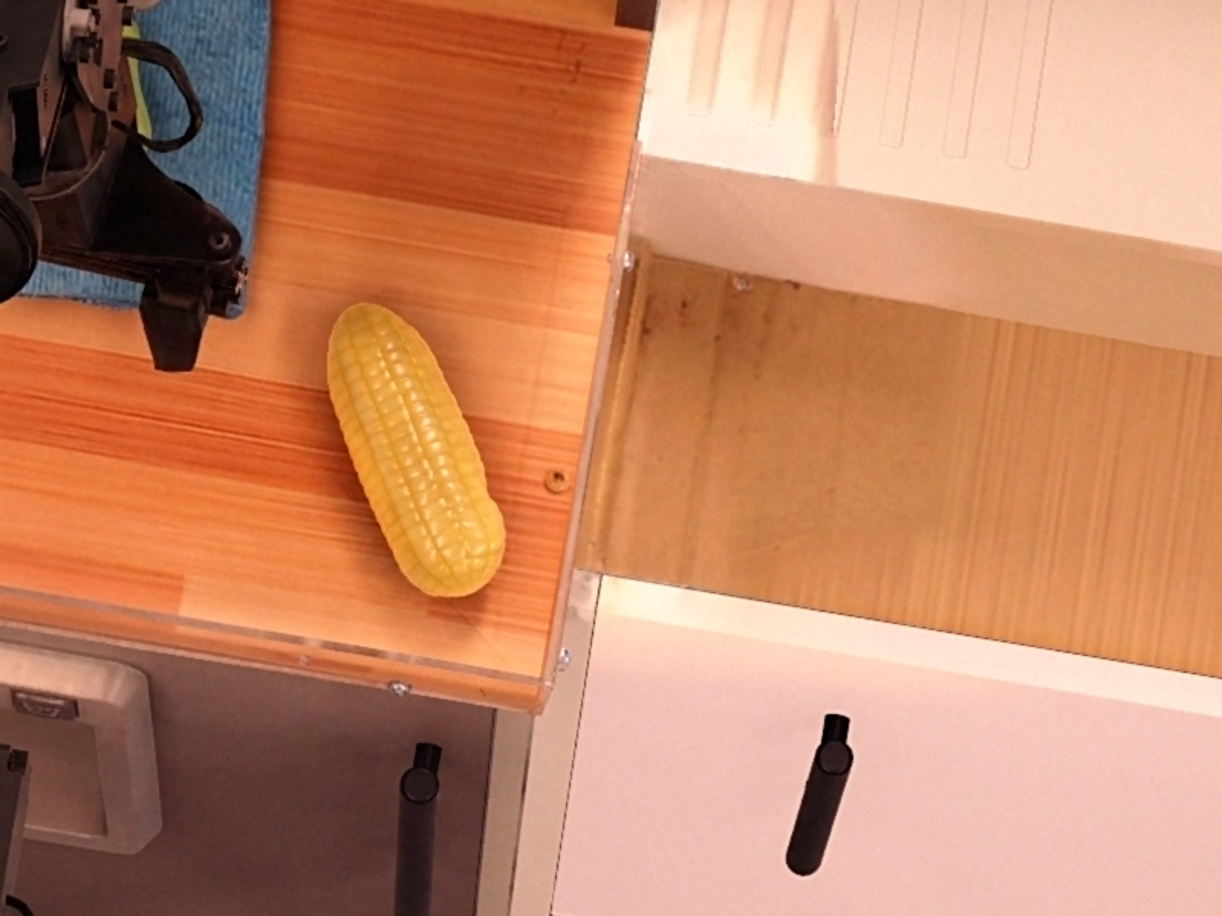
Question: How far does the yellow corn cob lie from the point of view of this shot? Tell me briefly.
Answer: Measured from the camera, the yellow corn cob is 173 cm away.

Question: how long is the yellow corn cob actually, not in the image
Tell me briefly.
Answer: Along its longest axis, the yellow corn cob measures 9 cm.

Question: Grasp planning: width of the yellow corn cob? Tell me briefly.
Answer: Side to side, the width of the yellow corn cob is about 3 cm.

